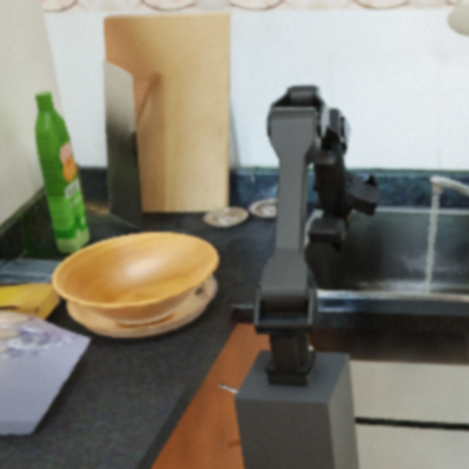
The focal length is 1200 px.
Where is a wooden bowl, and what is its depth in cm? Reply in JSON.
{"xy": [109, 288], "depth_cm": 197.1}
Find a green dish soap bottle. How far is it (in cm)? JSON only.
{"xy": [65, 169], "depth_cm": 211.9}
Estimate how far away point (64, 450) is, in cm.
162.7
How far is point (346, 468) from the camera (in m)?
1.83
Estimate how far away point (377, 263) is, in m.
2.32
